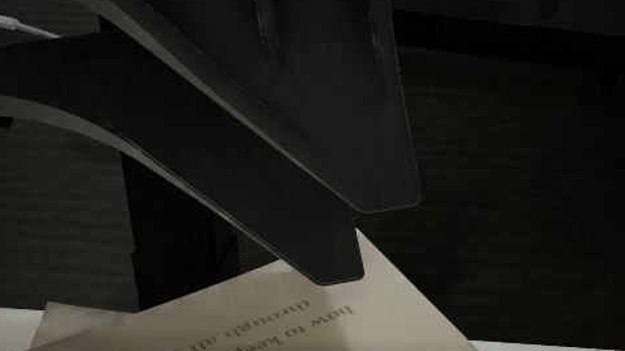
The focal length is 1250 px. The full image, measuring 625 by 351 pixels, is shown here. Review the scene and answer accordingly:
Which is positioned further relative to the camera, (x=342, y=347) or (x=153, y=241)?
(x=153, y=241)

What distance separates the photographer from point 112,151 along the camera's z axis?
5.971 ft

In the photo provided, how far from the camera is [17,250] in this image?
1.650m

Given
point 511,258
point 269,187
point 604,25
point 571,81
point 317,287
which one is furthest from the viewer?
point 604,25

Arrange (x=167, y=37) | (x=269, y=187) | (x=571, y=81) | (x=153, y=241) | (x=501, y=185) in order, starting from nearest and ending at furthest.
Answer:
(x=167, y=37) < (x=269, y=187) < (x=153, y=241) < (x=501, y=185) < (x=571, y=81)

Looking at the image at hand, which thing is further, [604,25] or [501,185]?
[604,25]

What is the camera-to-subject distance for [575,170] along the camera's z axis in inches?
68.88

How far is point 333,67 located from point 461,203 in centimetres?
147.1

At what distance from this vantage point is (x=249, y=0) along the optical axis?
0.244m

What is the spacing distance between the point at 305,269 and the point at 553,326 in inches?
48.78

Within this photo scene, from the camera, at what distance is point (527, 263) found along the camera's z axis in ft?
5.244

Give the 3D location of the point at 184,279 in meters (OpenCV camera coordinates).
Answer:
(-0.107, 0.087, 1.043)

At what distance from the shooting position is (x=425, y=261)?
1608 mm

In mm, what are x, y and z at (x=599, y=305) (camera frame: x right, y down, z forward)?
(353, 161, 1533)

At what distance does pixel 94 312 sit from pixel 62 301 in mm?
1196

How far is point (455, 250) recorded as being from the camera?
5.324 ft

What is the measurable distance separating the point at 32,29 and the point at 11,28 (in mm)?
40

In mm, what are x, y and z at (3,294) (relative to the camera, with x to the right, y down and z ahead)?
(-392, 150, 1584)

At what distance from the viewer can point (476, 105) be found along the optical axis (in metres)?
1.885

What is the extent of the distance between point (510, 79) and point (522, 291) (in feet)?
1.588

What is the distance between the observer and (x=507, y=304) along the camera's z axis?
5.053ft

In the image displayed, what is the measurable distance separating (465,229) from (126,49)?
4.442 feet

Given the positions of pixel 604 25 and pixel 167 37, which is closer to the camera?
pixel 167 37
